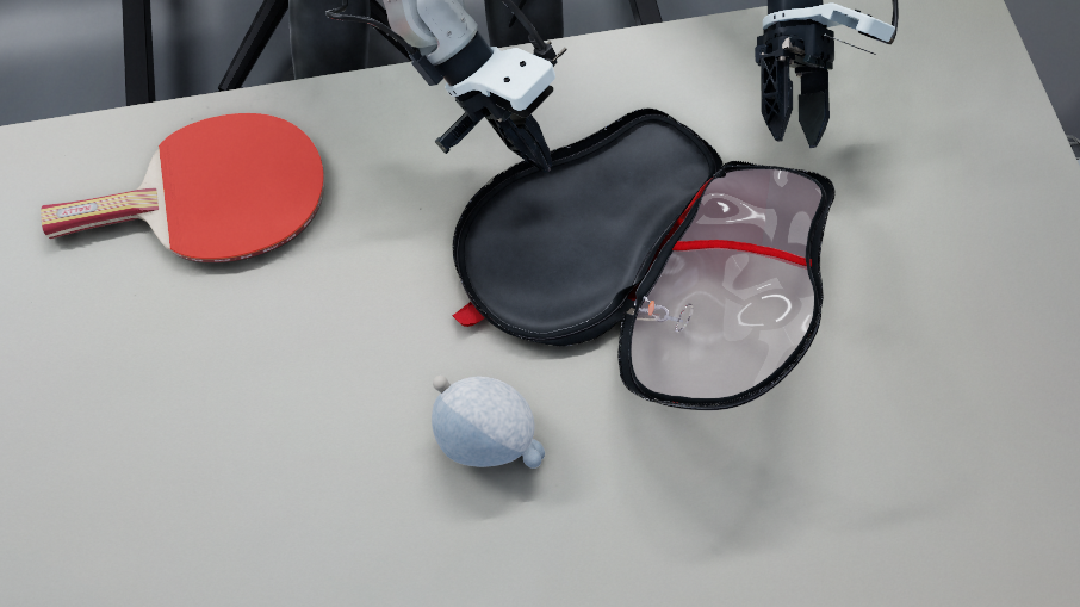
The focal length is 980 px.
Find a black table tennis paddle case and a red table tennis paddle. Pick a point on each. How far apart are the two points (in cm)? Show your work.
Black table tennis paddle case: at (637, 227), depth ≈ 93.0 cm
Red table tennis paddle: at (233, 215), depth ≈ 91.0 cm
Offset in the image plane ≈ 37.6 cm
Depth offset = 93.0 - 91.0 = 2.0 cm
Total distance = sqrt(offset in the image plane^2 + depth offset^2) = sqrt(37.6^2 + 2.0^2) = 37.7 cm
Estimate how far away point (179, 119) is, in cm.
96.6
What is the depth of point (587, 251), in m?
0.92
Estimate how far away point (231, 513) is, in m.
0.82
